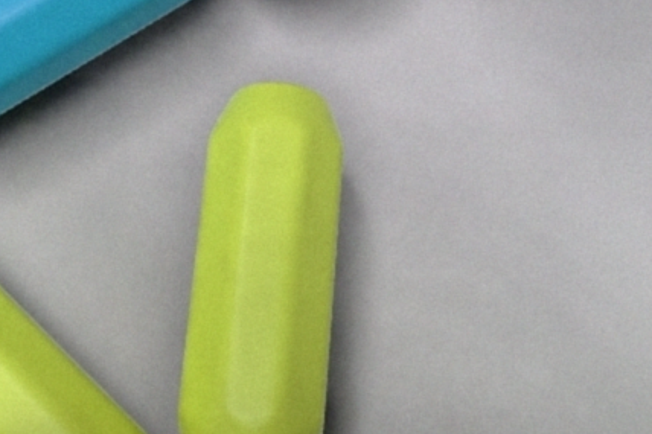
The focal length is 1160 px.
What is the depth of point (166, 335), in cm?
16.8
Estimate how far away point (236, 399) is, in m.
0.139
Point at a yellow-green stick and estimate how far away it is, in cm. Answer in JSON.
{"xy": [288, 238], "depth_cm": 14.6}
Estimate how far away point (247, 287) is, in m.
0.143
